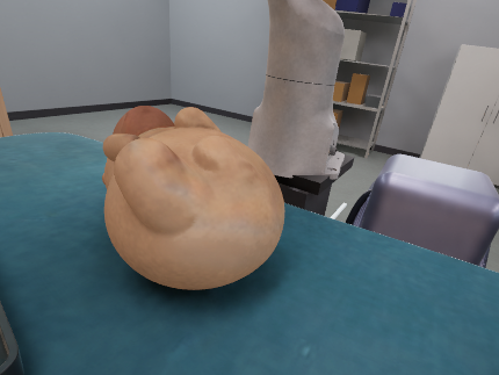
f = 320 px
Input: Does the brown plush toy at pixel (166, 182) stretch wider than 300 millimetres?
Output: No.
